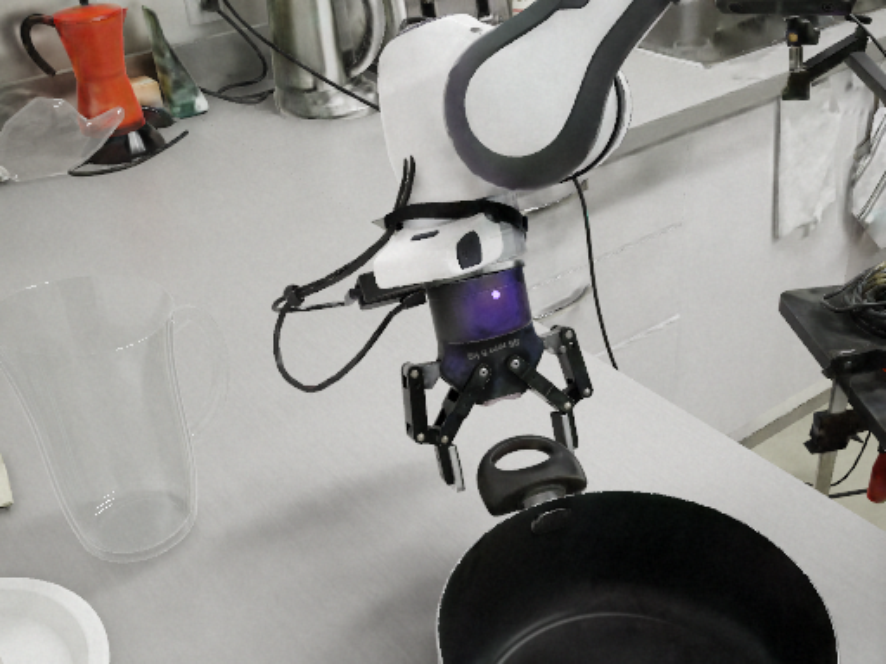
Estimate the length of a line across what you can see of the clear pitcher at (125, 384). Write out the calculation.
True size ~ 22.8 cm
Edges: (79, 277), (188, 530)
Size in pixels = sqrt((188 - 79)**2 + (530 - 277)**2) = 275 px
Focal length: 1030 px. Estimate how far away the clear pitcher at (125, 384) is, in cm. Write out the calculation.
Distance = focal length * true size / size in pixels = 1030 * 22.8 / 275 = 85.4 cm
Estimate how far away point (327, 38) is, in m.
1.688
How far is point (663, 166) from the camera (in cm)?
174.8
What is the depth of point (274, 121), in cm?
173.5
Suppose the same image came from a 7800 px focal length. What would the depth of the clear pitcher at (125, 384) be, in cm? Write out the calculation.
Distance = focal length * true size / size in pixels = 7800 * 22.8 / 275 = 646.7 cm
